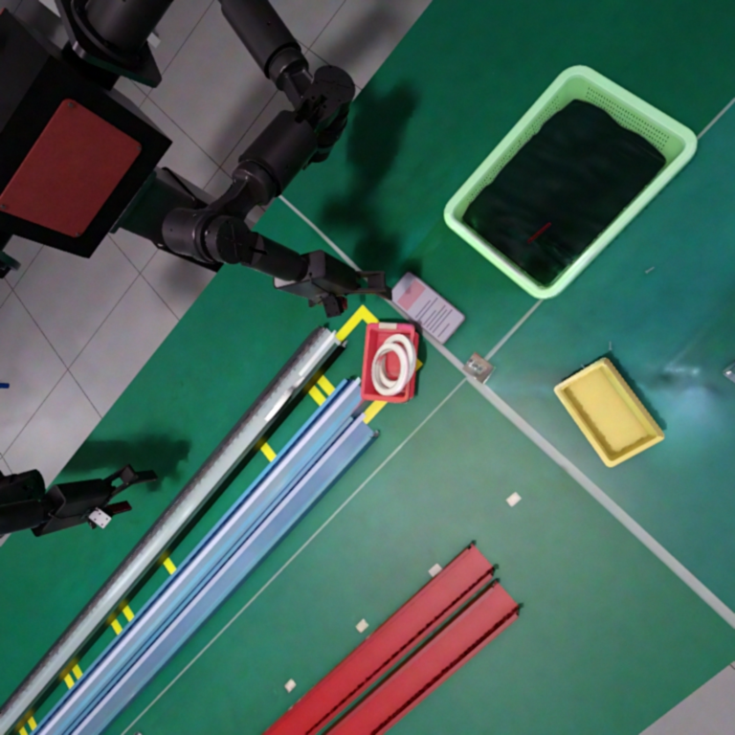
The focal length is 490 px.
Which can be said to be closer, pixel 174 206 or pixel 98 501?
pixel 98 501

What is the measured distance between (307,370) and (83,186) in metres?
0.557

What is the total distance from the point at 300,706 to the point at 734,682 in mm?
1206

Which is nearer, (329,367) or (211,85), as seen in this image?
(329,367)

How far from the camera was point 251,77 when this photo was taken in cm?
209.5

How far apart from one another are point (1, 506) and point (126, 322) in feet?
5.261

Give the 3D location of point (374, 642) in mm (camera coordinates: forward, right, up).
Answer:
(952, 14, -534)

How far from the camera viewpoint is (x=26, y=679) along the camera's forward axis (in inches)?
47.55

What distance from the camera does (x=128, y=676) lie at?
3.781 feet

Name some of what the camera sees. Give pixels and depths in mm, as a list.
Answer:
- silver metal rail [241, 447]: 1093 mm
- red rail [380, 710]: 937 mm
- white tape roll [401, 354]: 911 mm
- green plastic basket [572, 89]: 849 mm
- blue rail [314, 485]: 1024 mm
- dark cloth [553, 194]: 837 mm

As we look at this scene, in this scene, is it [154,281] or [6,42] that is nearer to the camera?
[6,42]

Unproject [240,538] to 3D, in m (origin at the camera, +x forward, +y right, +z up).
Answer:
(1.033, -0.267, -0.360)

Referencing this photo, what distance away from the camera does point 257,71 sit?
2.085 metres

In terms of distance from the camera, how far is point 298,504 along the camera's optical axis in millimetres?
1034

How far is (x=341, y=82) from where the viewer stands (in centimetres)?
73.6

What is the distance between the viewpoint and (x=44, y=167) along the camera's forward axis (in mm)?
865

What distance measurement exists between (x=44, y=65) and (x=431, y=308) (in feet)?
2.452

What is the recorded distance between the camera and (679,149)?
30.49 inches
